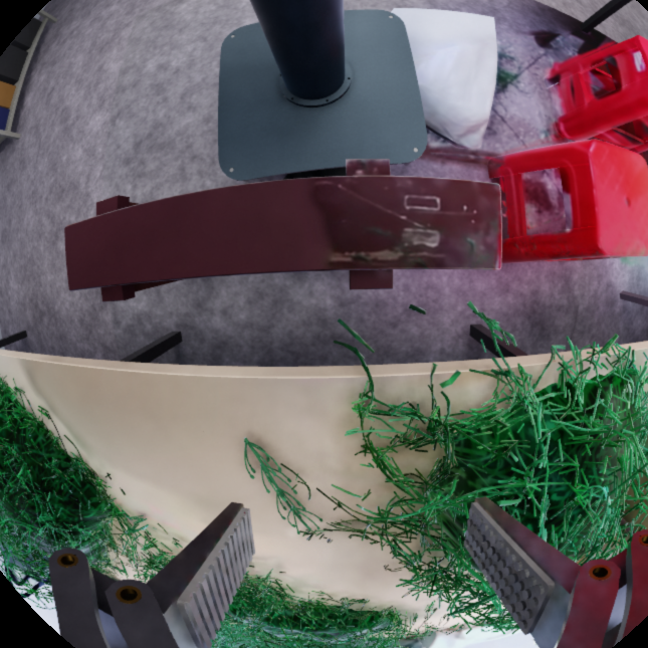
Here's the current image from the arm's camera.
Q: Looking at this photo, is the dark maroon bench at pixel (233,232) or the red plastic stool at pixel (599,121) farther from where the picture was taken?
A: the red plastic stool
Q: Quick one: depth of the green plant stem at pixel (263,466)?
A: about 20.3cm
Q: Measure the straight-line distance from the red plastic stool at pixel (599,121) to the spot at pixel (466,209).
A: about 93.0cm
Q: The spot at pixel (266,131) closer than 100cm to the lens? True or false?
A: true
